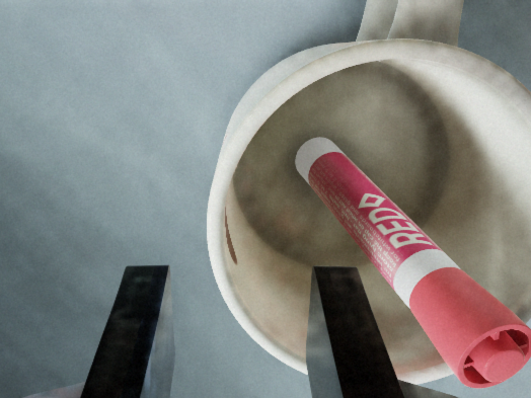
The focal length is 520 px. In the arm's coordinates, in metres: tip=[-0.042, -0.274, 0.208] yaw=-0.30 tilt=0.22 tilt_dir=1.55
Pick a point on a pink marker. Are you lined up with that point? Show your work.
Pink marker: pixel (382, 226)
Going straight down, the gripper lands at: (256, 170)
Gap right in the picture ≈ 0.039 m
Gap up in the picture ≈ -0.003 m
Picture right, in the arm's axes = (cos(yaw), sin(yaw)) = (cos(-0.30), sin(-0.30)) = (0.955, -0.296)
Picture up, in the arm's axes = (-sin(yaw), cos(yaw)) = (0.296, 0.955)
Move = gap right * picture right + gap up * picture up = 0.039 * (0.955, -0.296) + (-0.003) * (0.296, 0.955) = (0.036, -0.014) m
New position = tip + move = (-0.042, -0.274) + (0.036, -0.014) = (-0.006, -0.288) m
Length of the move = sqrt(0.036^2 + (-0.014)^2) = 0.039 m
Lined up (within 0.02 m)? 0.039 >= 0.02, so no
